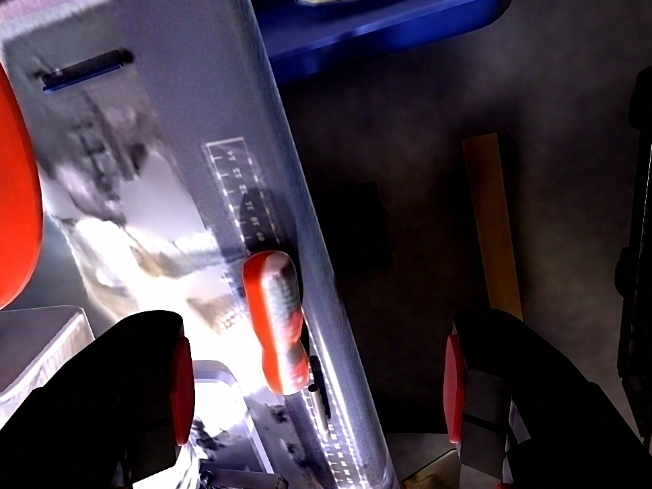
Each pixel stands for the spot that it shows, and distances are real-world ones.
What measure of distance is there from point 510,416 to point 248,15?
0.708 feet

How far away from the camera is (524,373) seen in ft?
0.528

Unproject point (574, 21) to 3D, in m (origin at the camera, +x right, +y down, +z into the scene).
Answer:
(0.413, -0.371, 0.856)

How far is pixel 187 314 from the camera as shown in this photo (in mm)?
343

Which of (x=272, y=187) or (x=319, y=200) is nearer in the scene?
(x=272, y=187)

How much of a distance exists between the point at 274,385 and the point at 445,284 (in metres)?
0.912

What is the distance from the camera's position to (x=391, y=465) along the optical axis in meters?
0.420

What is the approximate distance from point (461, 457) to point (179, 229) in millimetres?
205

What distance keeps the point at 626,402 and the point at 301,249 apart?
1252mm

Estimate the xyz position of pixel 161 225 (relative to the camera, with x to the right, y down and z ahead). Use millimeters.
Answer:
(-98, -11, 309)

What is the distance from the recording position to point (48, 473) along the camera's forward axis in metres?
0.121

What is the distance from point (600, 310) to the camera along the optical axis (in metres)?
1.122

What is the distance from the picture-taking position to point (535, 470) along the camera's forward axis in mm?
120

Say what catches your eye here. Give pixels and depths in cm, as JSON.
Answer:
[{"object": "orange handled short screwdriver", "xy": [272, 325], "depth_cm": 29.0}, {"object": "dark thin bar", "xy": [103, 71], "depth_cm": 26.1}]

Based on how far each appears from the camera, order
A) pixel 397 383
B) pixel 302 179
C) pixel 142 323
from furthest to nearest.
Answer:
1. pixel 397 383
2. pixel 302 179
3. pixel 142 323

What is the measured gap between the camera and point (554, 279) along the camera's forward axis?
1109mm

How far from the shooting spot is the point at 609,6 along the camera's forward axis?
2.737ft

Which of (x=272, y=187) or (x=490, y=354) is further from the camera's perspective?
(x=272, y=187)
